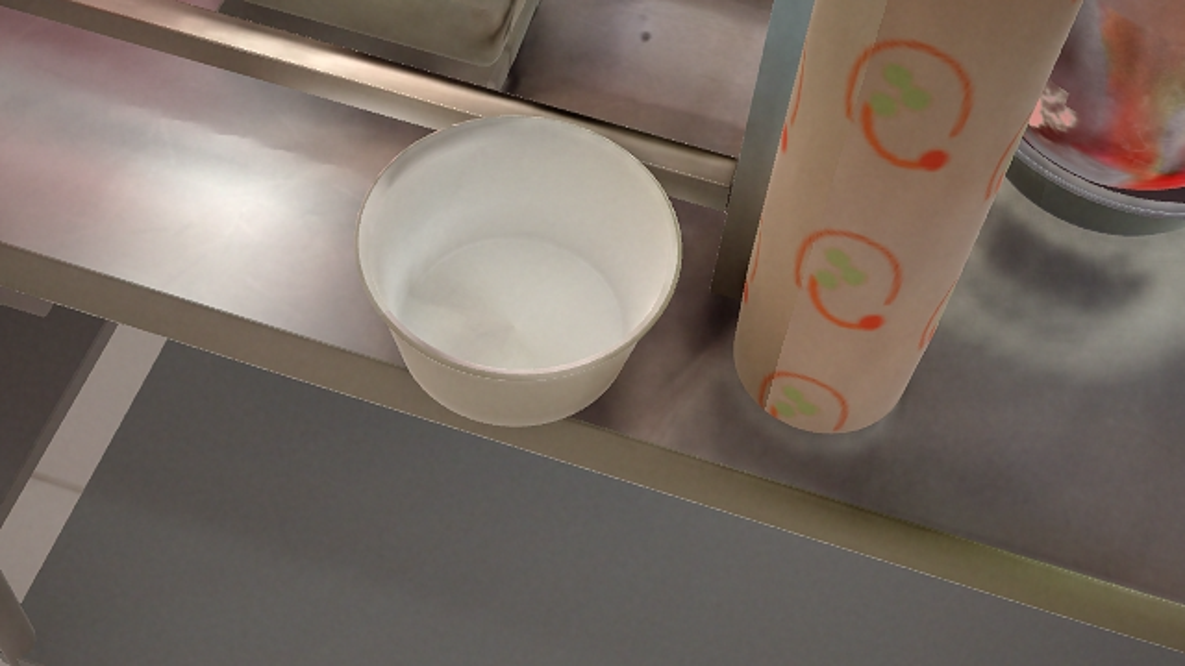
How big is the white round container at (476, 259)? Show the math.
True size ≈ 14.2 cm
Opposite edges: (419, 384), (598, 135)
Size in pixels = √((598 − 419)² + (384 − 135)²) = 307 px
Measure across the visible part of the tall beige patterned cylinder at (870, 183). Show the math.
True size ≈ 8.5 cm
Opposite edges: (779, 143), (979, 232)
Size in pixels = √((979 − 779)² + (232 − 143)²) = 219 px
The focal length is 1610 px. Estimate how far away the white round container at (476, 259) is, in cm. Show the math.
Distance = focal length × true size / size in pixels = 1610 × 14.2 / 307 = 74.5 cm
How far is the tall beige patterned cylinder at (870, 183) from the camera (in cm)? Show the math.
Distance = focal length × true size / size in pixels = 1610 × 8.5 / 219 = 62.5 cm
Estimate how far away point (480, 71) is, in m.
0.829
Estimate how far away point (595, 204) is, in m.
0.766
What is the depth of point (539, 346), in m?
0.762
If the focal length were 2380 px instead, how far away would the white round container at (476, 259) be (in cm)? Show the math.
Distance = focal length × true size / size in pixels = 2380 × 14.2 / 307 = 110.1 cm
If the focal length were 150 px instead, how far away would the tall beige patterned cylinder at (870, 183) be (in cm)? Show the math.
Distance = focal length × true size / size in pixels = 150 × 8.5 / 219 = 5.8 cm
